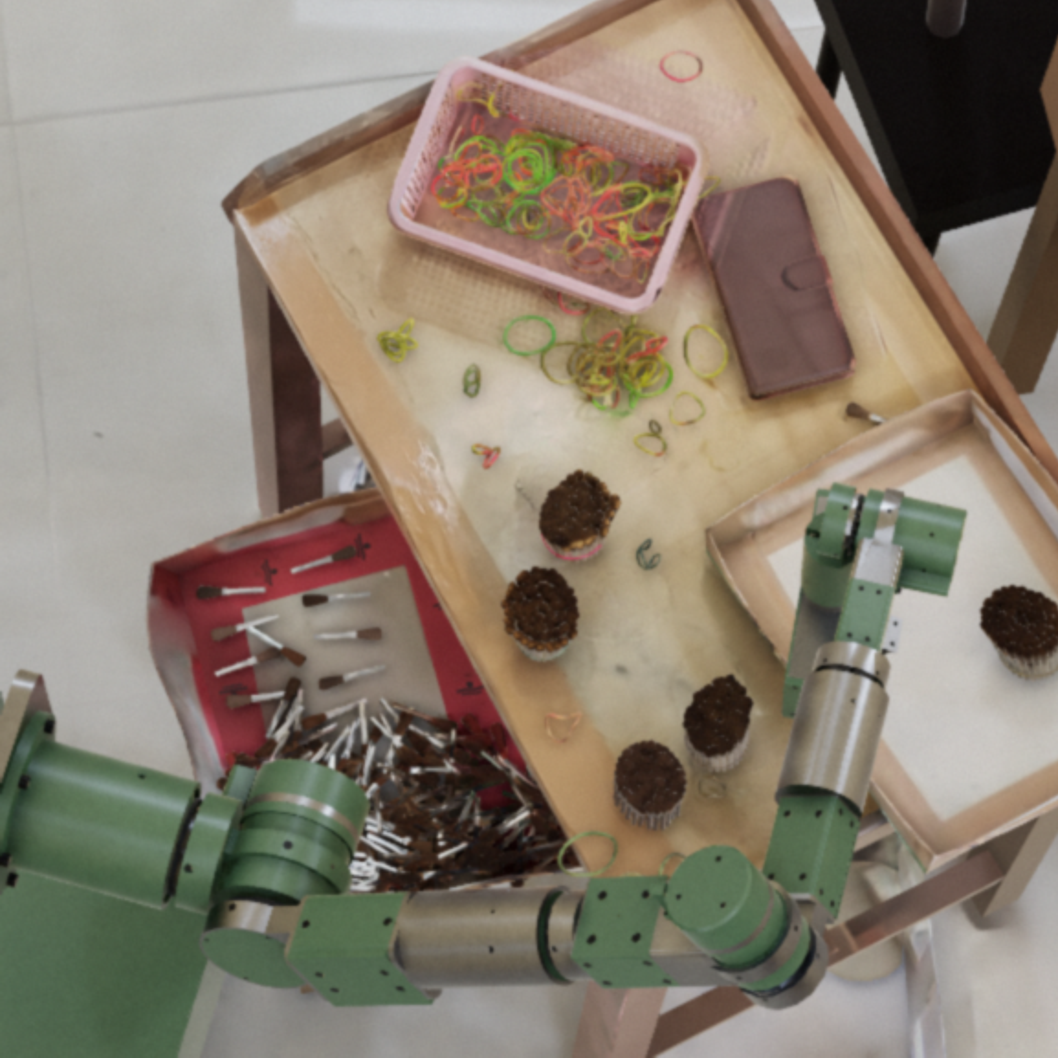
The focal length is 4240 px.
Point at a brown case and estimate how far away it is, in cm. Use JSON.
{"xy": [789, 323], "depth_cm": 340.2}
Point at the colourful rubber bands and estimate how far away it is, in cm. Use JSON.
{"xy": [618, 189], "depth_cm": 344.5}
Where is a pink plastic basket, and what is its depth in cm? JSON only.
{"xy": [488, 242], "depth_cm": 343.4}
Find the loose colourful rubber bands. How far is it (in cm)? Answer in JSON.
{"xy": [600, 389], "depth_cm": 339.3}
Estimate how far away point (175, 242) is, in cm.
423.0
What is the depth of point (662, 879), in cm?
276.7
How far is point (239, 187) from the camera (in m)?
3.427
